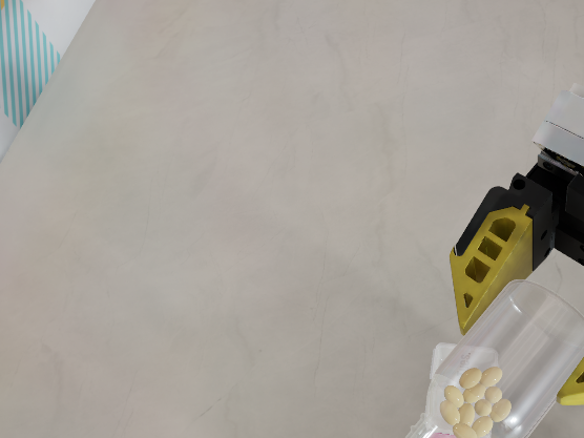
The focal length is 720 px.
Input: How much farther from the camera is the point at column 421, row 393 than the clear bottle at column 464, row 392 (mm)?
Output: 149
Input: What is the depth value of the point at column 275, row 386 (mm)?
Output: 476
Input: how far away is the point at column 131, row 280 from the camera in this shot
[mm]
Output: 548
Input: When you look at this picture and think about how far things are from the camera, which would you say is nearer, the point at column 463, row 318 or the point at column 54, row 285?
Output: point at column 463, row 318
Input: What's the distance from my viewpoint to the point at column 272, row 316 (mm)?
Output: 506
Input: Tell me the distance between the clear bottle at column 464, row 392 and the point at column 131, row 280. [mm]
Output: 314
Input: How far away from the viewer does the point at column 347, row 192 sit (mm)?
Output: 552
